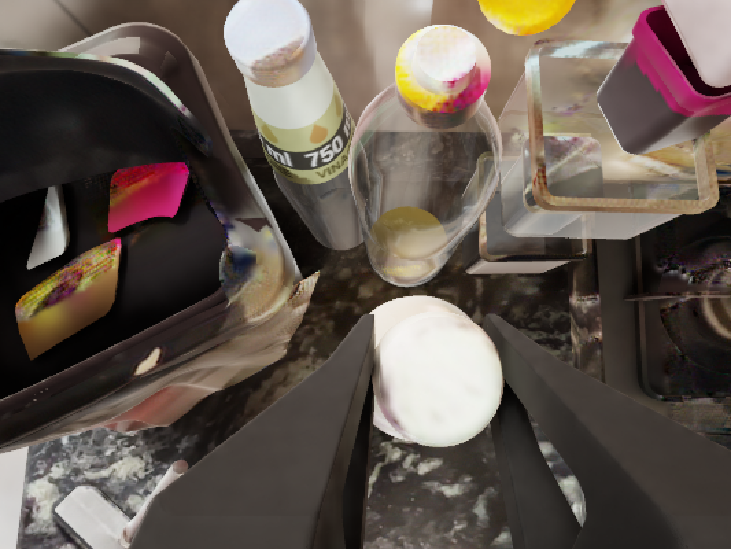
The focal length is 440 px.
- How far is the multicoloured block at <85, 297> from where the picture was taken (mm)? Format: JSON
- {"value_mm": 275}
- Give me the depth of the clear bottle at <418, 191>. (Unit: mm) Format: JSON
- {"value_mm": 173}
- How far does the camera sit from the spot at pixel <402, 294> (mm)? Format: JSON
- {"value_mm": 397}
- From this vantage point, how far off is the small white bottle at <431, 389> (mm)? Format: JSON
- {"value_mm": 97}
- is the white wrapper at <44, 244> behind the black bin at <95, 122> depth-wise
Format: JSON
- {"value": true}
